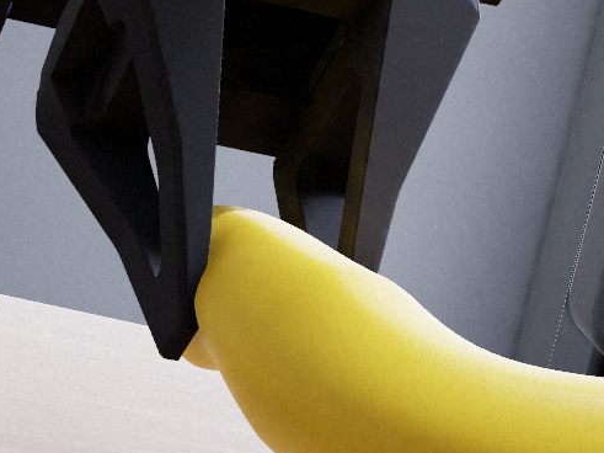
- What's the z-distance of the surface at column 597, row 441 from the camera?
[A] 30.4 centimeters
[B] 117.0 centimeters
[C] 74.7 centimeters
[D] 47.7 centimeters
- [A] 30.4 centimeters
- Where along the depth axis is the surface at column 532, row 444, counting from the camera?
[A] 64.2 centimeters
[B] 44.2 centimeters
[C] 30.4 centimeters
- [C] 30.4 centimeters
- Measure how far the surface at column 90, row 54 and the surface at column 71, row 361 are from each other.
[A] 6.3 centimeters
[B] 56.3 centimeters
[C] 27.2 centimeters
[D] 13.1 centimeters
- [C] 27.2 centimeters
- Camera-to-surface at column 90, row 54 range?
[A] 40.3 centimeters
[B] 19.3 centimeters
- [A] 40.3 centimeters
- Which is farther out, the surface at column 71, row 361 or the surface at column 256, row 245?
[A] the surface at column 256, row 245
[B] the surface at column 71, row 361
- [B] the surface at column 71, row 361
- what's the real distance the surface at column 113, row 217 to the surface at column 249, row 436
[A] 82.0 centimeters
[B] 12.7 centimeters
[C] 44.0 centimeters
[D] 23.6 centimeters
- [D] 23.6 centimeters
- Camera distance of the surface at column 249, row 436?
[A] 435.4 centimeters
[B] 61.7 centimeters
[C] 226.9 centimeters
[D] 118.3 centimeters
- [B] 61.7 centimeters
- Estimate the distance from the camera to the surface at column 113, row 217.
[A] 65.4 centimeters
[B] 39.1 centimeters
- [B] 39.1 centimeters
